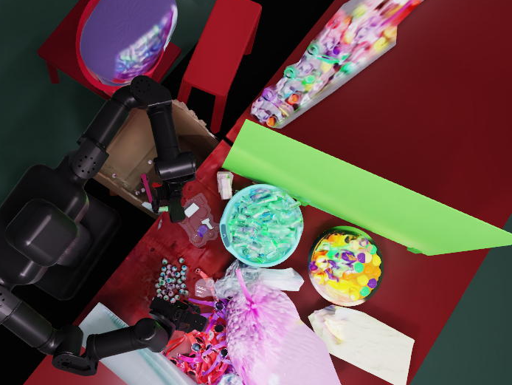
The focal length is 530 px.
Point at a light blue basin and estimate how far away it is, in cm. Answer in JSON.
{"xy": [233, 252], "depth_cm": 193.5}
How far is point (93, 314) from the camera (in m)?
1.77
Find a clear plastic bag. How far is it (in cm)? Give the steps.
Position in the image: (274, 281)
Opposite edges: (196, 282), (296, 271)
Span in the image = √((296 - 196)² + (282 - 271)²) = 101 px
Actual span ≈ 37.3 cm
Distance = focal length · actual span / span in the image = 530 · 37.3 / 101 = 195.7 cm
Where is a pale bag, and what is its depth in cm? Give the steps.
Position in the image: (344, 332)
Opposite edges: (309, 315), (409, 363)
Span in the image = √((409 - 309)² + (363 - 315)²) = 111 px
Actual span ≈ 39.6 cm
Distance = focal length · actual span / span in the image = 530 · 39.6 / 111 = 189.1 cm
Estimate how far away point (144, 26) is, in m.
2.23
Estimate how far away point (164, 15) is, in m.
2.26
